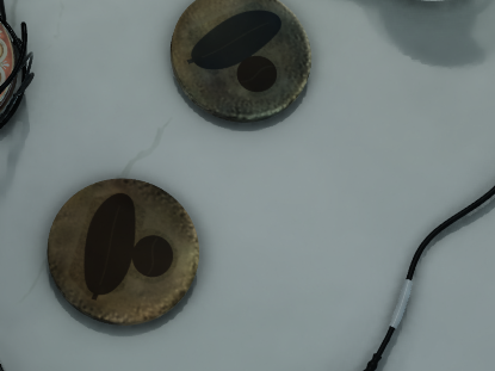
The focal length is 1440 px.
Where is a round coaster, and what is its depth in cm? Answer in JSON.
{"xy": [254, 51], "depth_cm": 102.8}
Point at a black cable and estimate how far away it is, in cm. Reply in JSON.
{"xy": [408, 279], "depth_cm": 101.1}
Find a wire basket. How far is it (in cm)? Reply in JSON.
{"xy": [22, 59], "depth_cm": 90.8}
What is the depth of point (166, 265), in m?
0.968
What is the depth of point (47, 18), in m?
1.007
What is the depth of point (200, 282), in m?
0.982
